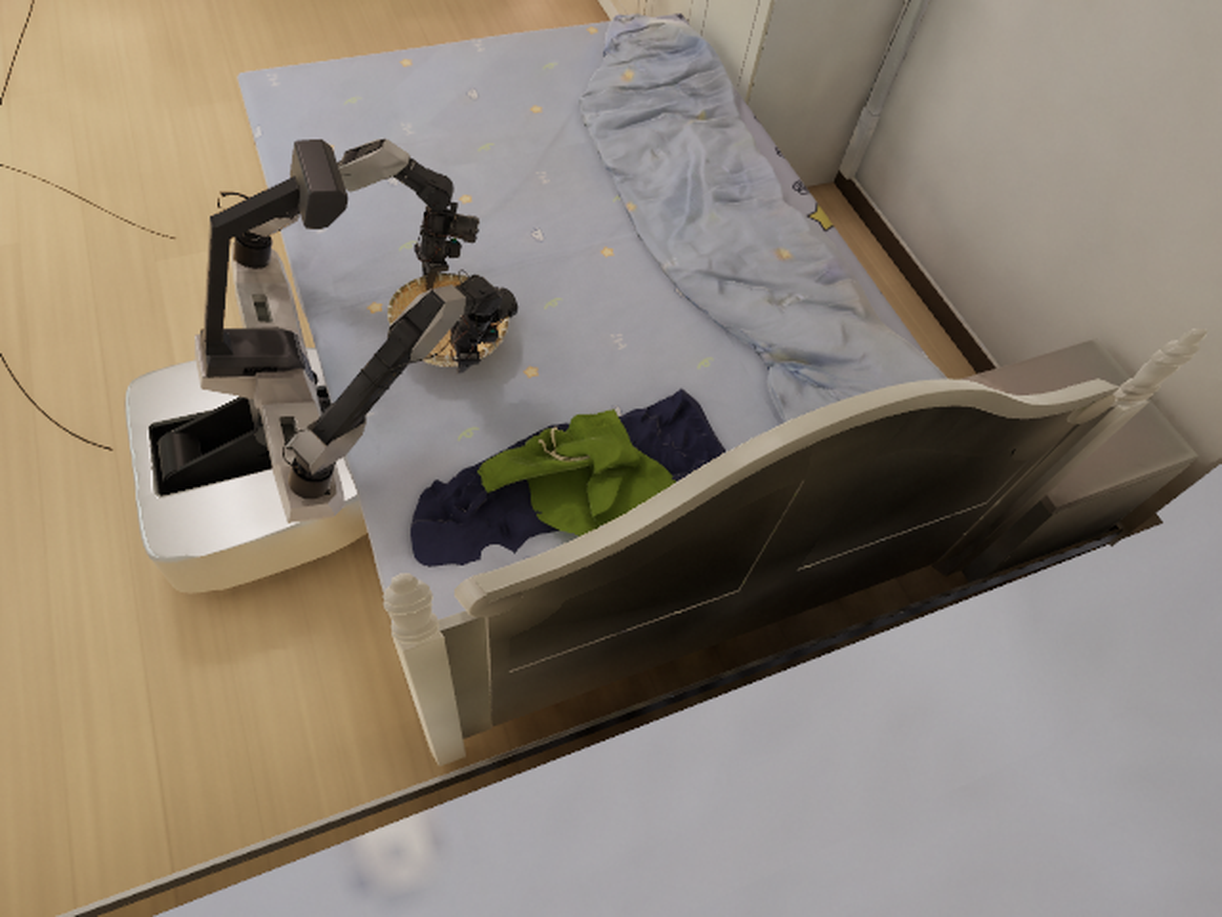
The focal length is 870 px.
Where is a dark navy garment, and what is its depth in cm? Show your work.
Pixel: (455, 509)
Opposite edges: (412, 544), (530, 492)
Size in pixels = √((530 - 412)² + (544 - 492)²) = 129 px
Physical size ≈ 27.6 cm
Distance from the camera = focal length · physical size / size in pixels = 870 · 27.6 / 129 = 186.1 cm
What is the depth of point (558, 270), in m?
2.29
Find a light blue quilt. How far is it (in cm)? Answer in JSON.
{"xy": [674, 197], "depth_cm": 244.3}
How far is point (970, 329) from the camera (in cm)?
281.9
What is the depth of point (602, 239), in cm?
236.3
